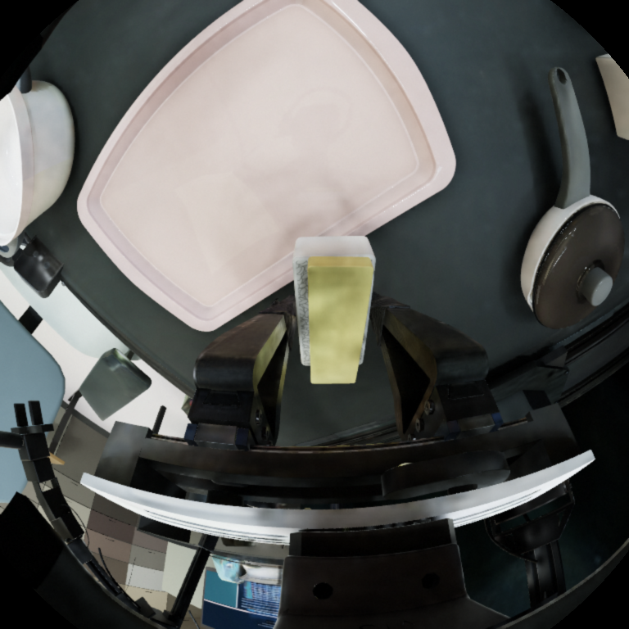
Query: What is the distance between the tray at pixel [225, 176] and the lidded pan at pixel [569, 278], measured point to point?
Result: Around 232 mm.
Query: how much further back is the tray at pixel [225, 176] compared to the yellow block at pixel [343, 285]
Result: 26 mm farther.
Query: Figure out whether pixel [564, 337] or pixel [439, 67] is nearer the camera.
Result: The nearer one is pixel [439, 67].
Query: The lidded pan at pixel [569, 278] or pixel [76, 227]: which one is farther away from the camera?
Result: I think pixel [76, 227].
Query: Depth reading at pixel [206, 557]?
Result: That's 318 mm.
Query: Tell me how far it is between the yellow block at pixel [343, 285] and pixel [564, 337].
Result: About 319 mm, straight-line.
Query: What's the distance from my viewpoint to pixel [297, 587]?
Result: Estimated at 25 mm.
